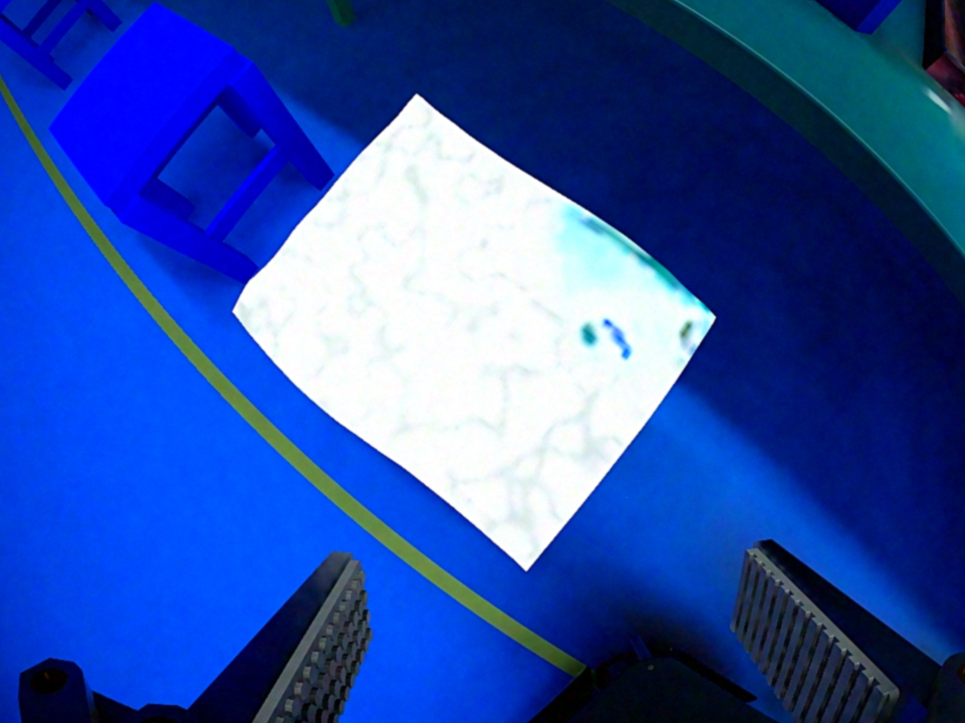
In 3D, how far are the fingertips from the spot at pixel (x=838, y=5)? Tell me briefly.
About 401 mm from the spot at pixel (x=838, y=5).
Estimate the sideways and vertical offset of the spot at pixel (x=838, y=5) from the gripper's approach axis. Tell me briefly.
Go 229 mm right and 289 mm up.
